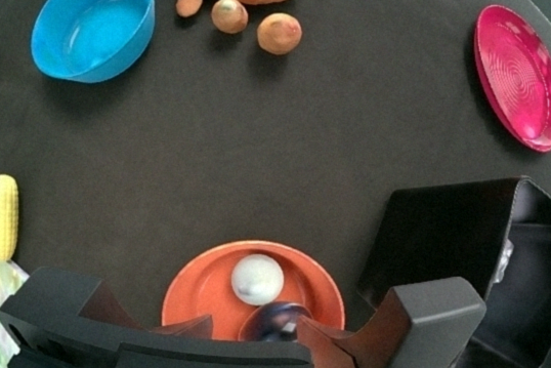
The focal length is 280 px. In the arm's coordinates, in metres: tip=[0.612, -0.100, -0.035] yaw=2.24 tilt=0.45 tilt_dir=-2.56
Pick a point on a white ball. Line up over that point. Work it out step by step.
White ball: at (262, 276)
Spot straight below the gripper: (254, 303)
Error right in the image ≈ 0.005 m
Error up in the image ≈ 0.020 m
Image right, in the arm's axes = (cos(yaw), sin(yaw)) = (cos(2.24), sin(2.24)) = (-0.620, 0.784)
Image up, in the arm's axes = (-sin(yaw), cos(yaw)) = (-0.784, -0.620)
Move = error right × image right + error up × image up = 0.005 × (-0.620, 0.784) + 0.020 × (-0.784, -0.620) = (-0.019, -0.008) m
New position = tip + move = (0.612, -0.100) + (-0.019, -0.008) = (0.593, -0.108) m
Distance to move = √((-0.019)² + (-0.008)²) = 0.021 m
Already lined up (within 0.02 m)? 0.021 ≥ 0.02, so no
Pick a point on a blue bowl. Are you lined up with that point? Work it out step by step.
Blue bowl: at (72, 32)
Spot straight below the gripper: (254, 303)
Error right in the image ≈ -0.184 m
Error up in the image ≈ 0.219 m
Image right, in the arm's axes = (cos(yaw), sin(yaw)) = (cos(2.24), sin(2.24)) = (-0.620, 0.784)
Image up, in the arm's axes = (-sin(yaw), cos(yaw)) = (-0.784, -0.620)
Move = error right × image right + error up × image up = -0.184 × (-0.620, 0.784) + 0.219 × (-0.784, -0.620) = (-0.058, -0.280) m
New position = tip + move = (0.612, -0.100) + (-0.058, -0.280) = (0.554, -0.380) m
Distance to move = √((-0.058)² + (-0.280)²) = 0.286 m
Lined up (within 0.02 m)? 0.286 ≥ 0.02, so no
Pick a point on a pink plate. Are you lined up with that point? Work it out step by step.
Pink plate: at (502, 57)
Spot straight below the gripper: (254, 303)
Error right in the image ≈ 0.290 m
Error up in the image ≈ 0.232 m
Image right, in the arm's axes = (cos(yaw), sin(yaw)) = (cos(2.24), sin(2.24)) = (-0.620, 0.784)
Image up, in the arm's axes = (-sin(yaw), cos(yaw)) = (-0.784, -0.620)
Move = error right × image right + error up × image up = 0.290 × (-0.620, 0.784) + 0.232 × (-0.784, -0.620) = (-0.362, 0.084) m
New position = tip + move = (0.612, -0.100) + (-0.362, 0.084) = (0.250, -0.016) m
Distance to move = √((-0.362)² + 0.084²) = 0.372 m
Lined up (within 0.02 m)? 0.372 ≥ 0.02, so no
